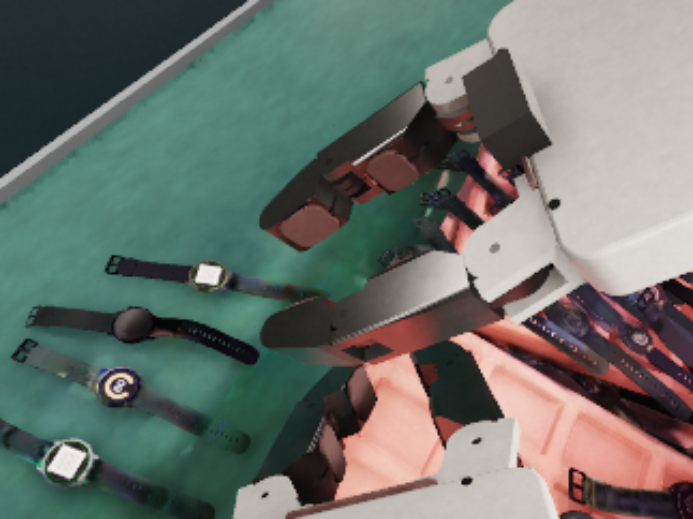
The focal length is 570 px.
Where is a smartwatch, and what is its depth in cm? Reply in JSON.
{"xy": [473, 217], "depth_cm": 65.1}
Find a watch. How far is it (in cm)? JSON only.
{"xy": [627, 335], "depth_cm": 58.0}
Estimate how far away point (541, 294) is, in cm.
24.7
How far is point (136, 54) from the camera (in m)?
0.823
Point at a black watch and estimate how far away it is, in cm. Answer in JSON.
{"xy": [136, 329], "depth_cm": 59.3}
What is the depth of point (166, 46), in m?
0.843
